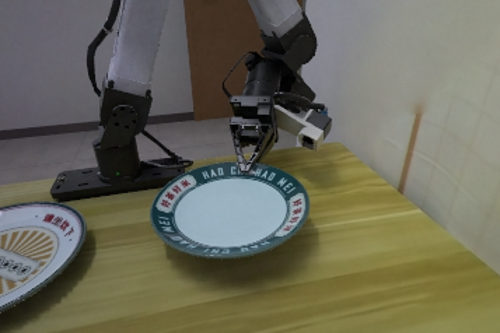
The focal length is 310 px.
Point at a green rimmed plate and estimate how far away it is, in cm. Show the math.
Position in the image: (242, 203)
Opposite edges: (150, 209), (309, 209)
Apparent size = 309 - 150 = 159 px
Actual size ≈ 18.4 cm
Distance from the camera = focal length * actual size / apparent size = 310 * 18.4 / 159 = 35.9 cm
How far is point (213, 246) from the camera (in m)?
0.322
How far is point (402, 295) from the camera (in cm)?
31.2
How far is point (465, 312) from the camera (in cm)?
29.5
